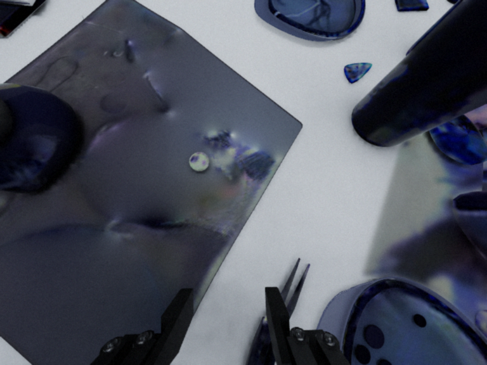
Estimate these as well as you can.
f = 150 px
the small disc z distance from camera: 6in
